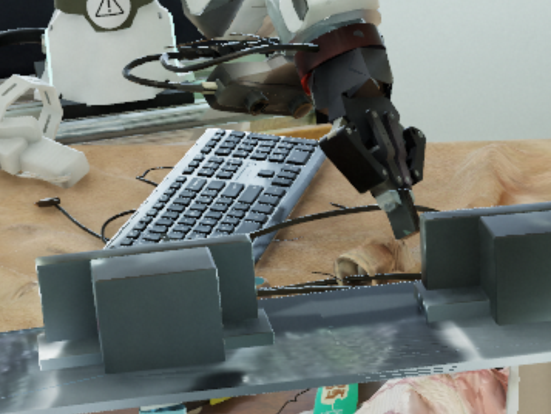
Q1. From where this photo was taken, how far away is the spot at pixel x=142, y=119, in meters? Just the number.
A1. 2.09

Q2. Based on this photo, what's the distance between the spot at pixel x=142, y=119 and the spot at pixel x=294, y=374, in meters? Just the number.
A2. 1.30

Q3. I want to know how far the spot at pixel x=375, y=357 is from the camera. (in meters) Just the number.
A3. 0.82

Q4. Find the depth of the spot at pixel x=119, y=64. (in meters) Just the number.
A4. 2.08

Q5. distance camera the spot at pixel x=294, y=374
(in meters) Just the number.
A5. 0.81

